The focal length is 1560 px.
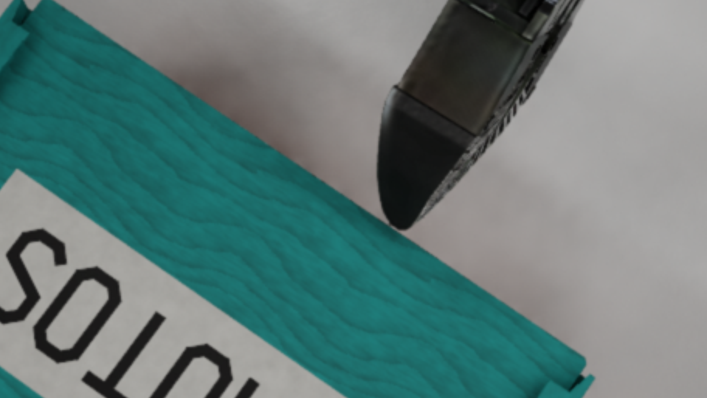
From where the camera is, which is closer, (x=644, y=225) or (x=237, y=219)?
(x=237, y=219)

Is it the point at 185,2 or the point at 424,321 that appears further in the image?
the point at 185,2

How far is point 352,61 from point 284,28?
0.028 meters

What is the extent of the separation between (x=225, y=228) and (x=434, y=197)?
66 mm

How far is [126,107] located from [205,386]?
9.2 centimetres

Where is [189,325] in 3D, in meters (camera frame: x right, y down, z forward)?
(-0.049, 0.038, 0.469)

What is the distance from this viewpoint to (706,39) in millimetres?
576

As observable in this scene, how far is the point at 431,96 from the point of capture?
43.3 cm

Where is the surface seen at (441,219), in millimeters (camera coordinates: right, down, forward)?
(31, 7, 558)

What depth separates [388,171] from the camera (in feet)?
1.494

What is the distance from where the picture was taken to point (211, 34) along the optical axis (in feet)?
1.894

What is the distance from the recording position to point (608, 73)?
57.2cm

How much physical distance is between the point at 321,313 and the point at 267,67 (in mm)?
135

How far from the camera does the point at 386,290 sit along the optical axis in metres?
0.472

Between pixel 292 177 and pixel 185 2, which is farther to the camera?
pixel 185 2

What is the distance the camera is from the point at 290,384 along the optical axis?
46.4cm

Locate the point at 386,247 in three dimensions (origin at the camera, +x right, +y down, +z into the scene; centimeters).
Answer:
(1.0, 1.5, 47.5)

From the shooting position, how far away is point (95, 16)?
58.0cm

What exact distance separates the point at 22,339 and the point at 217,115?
0.301 ft

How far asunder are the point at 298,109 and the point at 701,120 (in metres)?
0.147

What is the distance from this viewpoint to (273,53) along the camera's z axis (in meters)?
0.575
